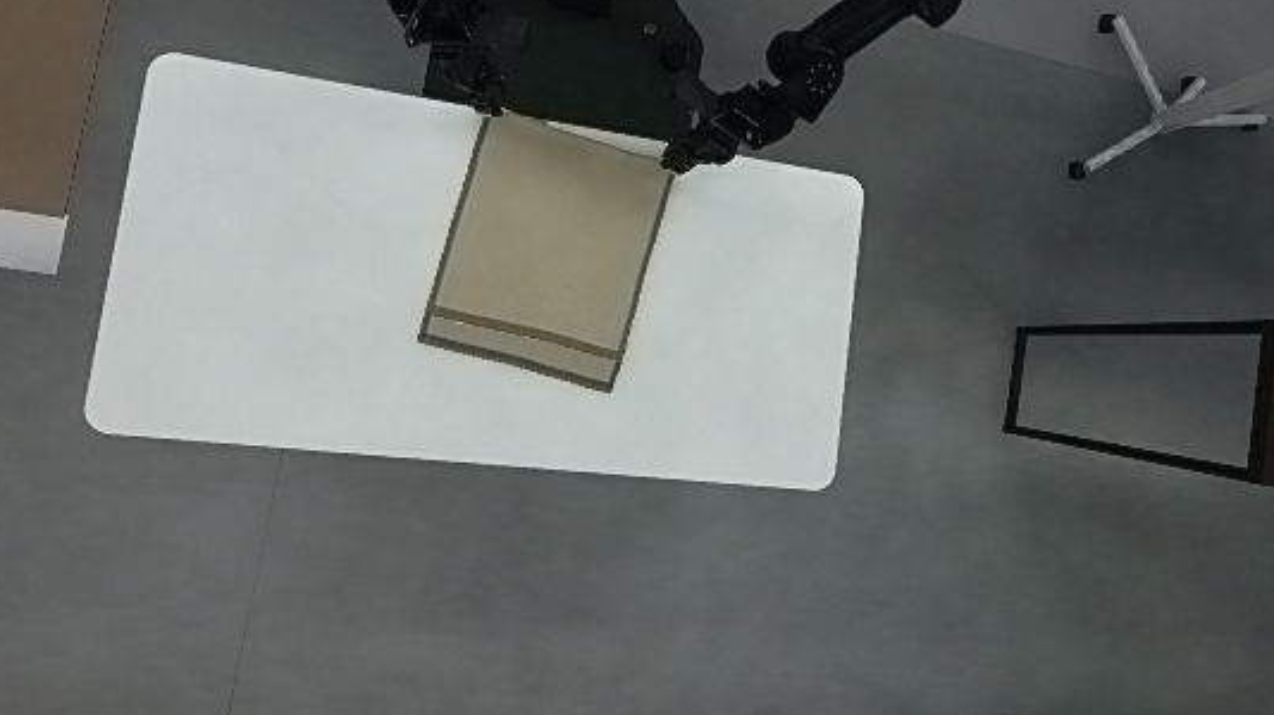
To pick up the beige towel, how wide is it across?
33 cm.
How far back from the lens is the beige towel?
134 cm.
